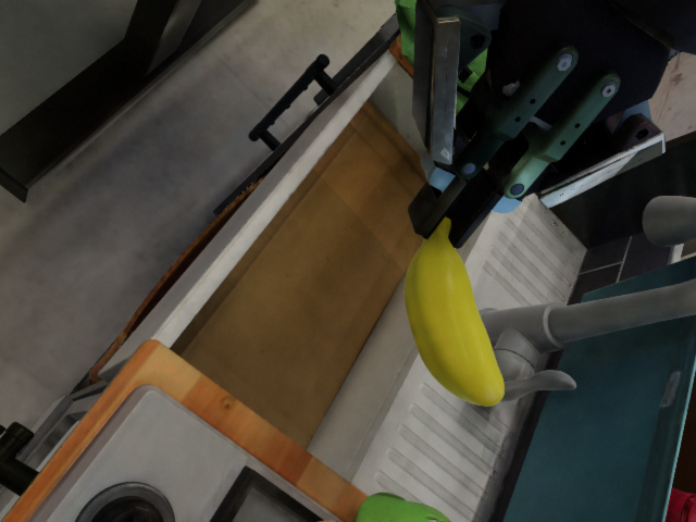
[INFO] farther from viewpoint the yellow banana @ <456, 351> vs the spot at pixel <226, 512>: spot at pixel <226, 512>
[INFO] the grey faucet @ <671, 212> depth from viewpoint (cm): 40
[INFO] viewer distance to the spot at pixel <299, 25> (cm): 120
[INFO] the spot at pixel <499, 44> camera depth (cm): 22
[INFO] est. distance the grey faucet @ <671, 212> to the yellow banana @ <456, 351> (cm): 23
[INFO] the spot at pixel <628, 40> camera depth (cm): 22
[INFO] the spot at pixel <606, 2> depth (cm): 20
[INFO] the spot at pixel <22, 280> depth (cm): 83
